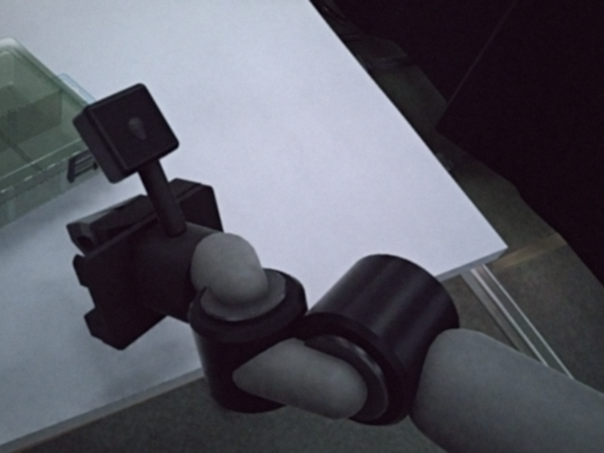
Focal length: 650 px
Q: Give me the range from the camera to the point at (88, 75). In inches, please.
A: 24.1 inches
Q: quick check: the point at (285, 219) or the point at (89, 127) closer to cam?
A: The point at (89, 127)
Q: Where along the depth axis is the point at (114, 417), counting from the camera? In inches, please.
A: 43.7 inches
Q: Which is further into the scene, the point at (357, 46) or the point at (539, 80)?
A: The point at (357, 46)
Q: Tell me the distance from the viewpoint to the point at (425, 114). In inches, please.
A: 76.9 inches
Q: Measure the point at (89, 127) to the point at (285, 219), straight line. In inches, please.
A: 10.5 inches
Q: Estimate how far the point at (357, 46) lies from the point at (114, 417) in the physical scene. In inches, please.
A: 55.0 inches
